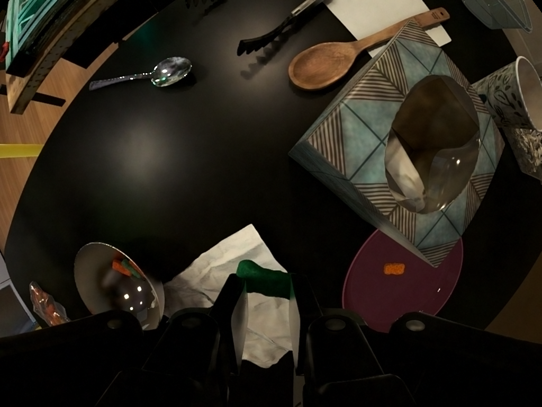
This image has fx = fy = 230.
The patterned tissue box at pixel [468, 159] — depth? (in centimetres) 10.0 centimeters.
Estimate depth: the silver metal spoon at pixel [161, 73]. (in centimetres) 21.1 centimeters.
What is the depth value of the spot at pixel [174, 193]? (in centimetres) 23.5 centimeters.
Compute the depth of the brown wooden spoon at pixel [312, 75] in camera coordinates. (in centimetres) 20.9 centimeters.
